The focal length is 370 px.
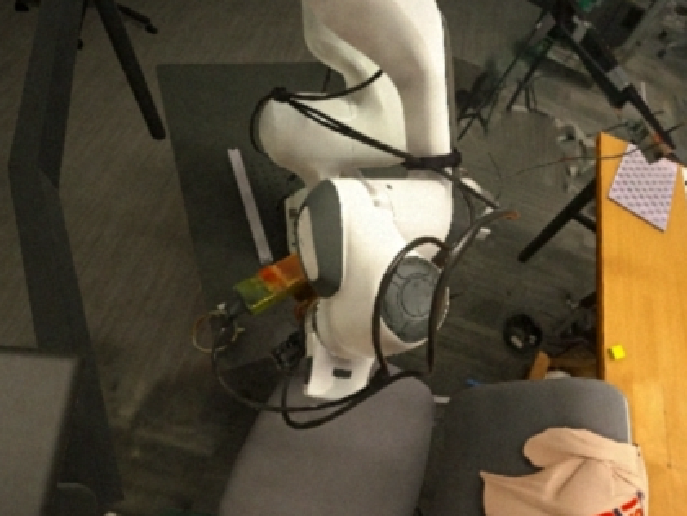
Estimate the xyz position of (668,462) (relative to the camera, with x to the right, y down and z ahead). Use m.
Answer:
(0.655, 0.414, 0.629)

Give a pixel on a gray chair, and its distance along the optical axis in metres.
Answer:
(322,500), 0.863 metres

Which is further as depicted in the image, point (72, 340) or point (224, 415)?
point (224, 415)

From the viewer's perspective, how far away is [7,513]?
7.72 inches

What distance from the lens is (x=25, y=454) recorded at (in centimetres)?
20.8

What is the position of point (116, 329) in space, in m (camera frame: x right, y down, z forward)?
(-0.822, 0.278, 1.553)

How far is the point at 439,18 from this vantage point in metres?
0.344

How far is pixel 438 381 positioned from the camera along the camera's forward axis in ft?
5.066

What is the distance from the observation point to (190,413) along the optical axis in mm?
1420

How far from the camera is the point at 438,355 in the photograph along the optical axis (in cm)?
160.3

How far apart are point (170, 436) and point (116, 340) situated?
41.9cm

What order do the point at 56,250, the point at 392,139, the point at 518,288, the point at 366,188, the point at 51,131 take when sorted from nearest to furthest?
the point at 366,188, the point at 56,250, the point at 51,131, the point at 392,139, the point at 518,288

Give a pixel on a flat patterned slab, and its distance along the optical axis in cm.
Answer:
(633, 175), 101.9 cm

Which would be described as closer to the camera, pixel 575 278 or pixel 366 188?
pixel 366 188

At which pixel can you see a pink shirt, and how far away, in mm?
[562, 511], 510 mm

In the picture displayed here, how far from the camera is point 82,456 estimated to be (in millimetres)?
323

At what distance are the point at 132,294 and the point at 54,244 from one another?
4.362 ft

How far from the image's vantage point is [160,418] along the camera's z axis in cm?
140.7

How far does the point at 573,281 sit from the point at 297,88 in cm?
167.4

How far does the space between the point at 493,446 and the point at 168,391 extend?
119.1 cm
